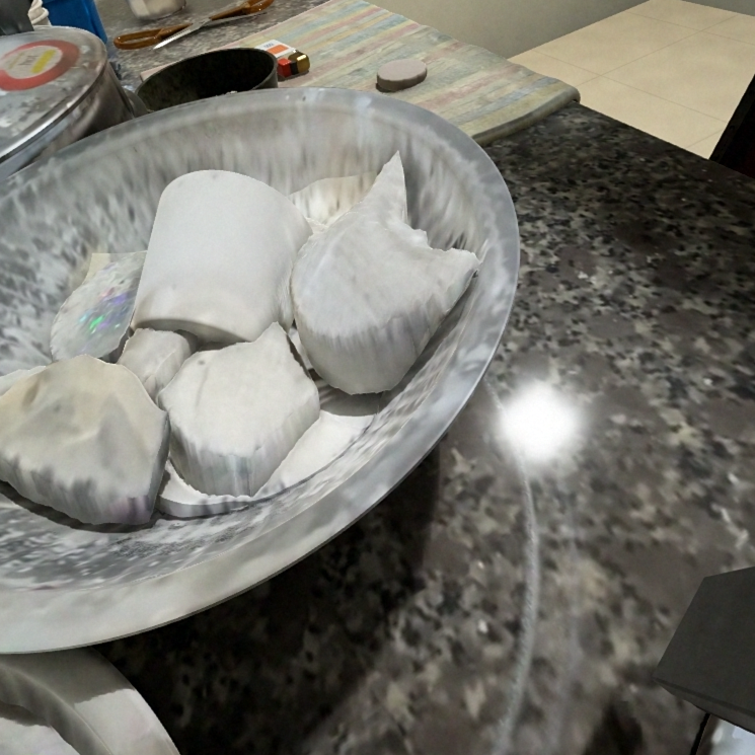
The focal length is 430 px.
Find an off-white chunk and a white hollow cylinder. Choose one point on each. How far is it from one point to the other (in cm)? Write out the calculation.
Off-white chunk: pixel (104, 424), depth ≈ 9.7 cm
White hollow cylinder: pixel (205, 281), depth ≈ 11.2 cm
Offset across the image ≈ 4.0 cm
Depth offset = 11.2 - 9.7 = 1.5 cm
Straight-line distance = sqrt(offset across the image^2 + depth offset^2) = sqrt(4.0^2 + 1.5^2) = 4.3 cm
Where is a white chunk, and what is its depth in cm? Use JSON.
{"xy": [208, 403], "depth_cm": 10.5}
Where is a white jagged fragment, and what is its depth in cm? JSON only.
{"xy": [400, 299], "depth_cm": 10.1}
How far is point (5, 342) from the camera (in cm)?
13.5
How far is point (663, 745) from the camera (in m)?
0.09
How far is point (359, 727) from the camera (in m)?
0.10
